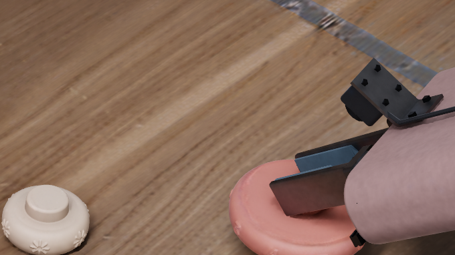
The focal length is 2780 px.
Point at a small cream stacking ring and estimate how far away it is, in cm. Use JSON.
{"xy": [41, 211], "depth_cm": 159.8}
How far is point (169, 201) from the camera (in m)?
1.66
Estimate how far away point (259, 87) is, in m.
1.75
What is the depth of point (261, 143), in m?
1.71
